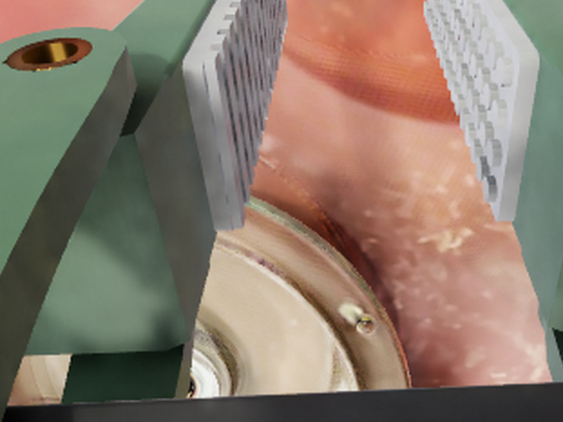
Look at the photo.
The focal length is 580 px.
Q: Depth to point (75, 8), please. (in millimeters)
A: approximately 204 millimeters
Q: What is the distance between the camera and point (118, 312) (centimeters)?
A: approximately 5.6 centimeters
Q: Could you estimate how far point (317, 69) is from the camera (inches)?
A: approximately 7.6 inches
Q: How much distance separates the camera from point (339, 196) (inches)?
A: approximately 8.4 inches
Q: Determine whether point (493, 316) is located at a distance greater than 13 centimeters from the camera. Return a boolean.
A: true
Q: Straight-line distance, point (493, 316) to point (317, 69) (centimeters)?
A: approximately 11.6 centimeters
